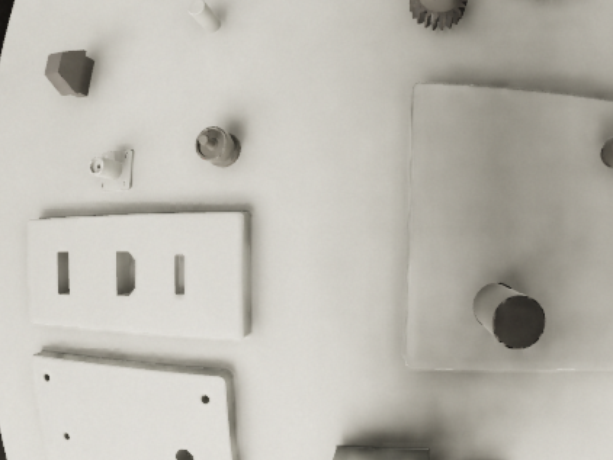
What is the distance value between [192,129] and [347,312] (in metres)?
0.10

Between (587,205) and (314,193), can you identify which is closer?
(587,205)

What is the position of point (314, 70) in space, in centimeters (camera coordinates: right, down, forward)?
(0.1, -6.5, 18.3)

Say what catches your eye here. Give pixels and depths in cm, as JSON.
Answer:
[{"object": "gray peg", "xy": [523, 325], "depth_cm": 11.7}]

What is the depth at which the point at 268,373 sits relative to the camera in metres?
0.18

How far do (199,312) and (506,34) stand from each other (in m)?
0.17

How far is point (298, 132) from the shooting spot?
18.3 centimetres

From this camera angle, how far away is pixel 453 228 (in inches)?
6.16

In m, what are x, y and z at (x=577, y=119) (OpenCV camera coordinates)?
(0.098, -0.044, 0.148)

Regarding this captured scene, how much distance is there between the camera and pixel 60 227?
0.649 ft

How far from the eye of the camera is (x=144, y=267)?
7.36 inches

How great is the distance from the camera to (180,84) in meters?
0.20

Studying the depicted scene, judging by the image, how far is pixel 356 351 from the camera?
17.6 cm

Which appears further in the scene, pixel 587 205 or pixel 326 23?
pixel 326 23

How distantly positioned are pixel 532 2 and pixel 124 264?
0.684ft

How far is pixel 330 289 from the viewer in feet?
0.59

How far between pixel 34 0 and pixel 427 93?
0.760ft
